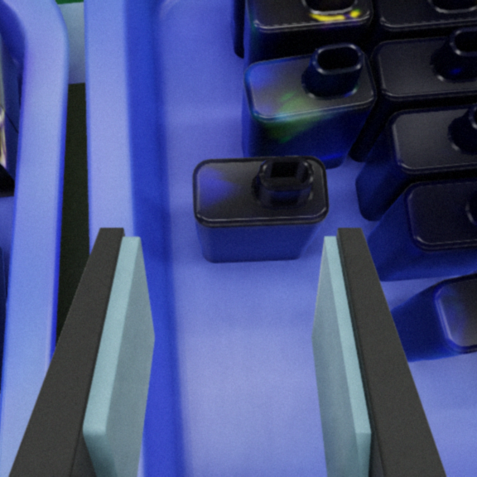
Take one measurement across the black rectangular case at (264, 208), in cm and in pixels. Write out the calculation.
Physical size ≈ 4.3 cm
Endpoints: (193, 211), (329, 206)
Apparent size = sqrt((329 - 193)^2 + (211 - 206)^2) = 136 px
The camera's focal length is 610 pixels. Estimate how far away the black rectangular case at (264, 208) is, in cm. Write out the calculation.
Distance from the camera = focal length * physical size / apparent size = 610 * 4.3 / 136 = 19.3 cm
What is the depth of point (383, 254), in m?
0.224
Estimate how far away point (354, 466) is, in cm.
8.2
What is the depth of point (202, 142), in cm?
25.7
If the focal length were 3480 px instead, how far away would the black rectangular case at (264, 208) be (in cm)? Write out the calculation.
Distance from the camera = focal length * physical size / apparent size = 3480 * 4.3 / 136 = 110.0 cm
